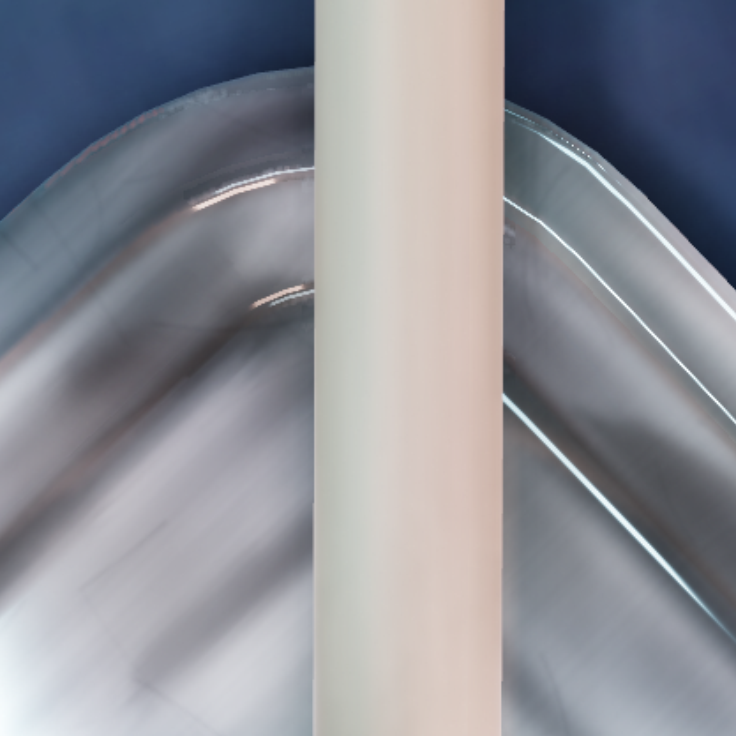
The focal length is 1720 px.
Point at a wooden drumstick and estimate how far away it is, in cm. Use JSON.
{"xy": [420, 482], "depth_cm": 14.4}
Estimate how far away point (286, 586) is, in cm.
17.3
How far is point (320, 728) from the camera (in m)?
0.149
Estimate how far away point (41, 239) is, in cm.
15.8
